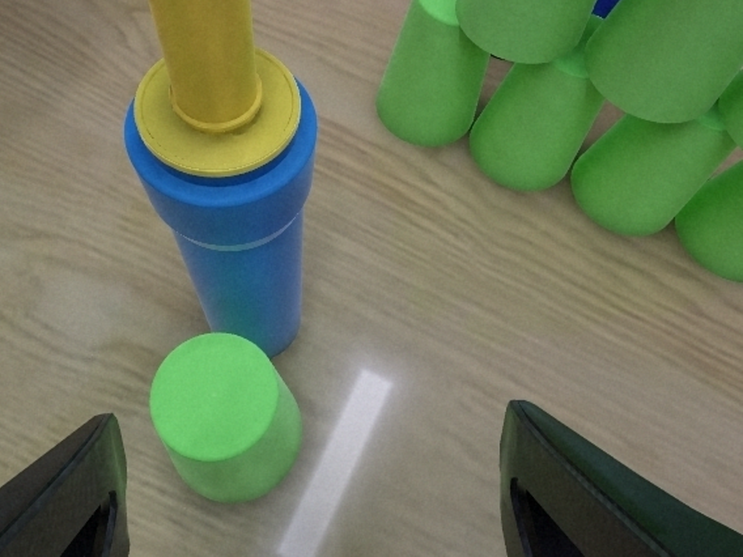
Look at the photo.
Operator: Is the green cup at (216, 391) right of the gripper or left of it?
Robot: left
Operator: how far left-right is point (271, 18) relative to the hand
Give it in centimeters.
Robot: 1.7 cm left
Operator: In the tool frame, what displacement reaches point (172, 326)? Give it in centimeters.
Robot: 6.6 cm left / 9.4 cm down / 17.3 cm forward
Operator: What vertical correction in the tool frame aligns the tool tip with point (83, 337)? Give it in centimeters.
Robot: 9.6 cm down
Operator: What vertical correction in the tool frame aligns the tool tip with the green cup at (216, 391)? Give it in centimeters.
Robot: 5.8 cm down
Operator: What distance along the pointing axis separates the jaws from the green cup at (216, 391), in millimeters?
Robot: about 82 mm
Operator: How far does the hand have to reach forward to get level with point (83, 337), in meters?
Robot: about 0.168 m
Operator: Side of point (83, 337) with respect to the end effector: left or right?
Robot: left
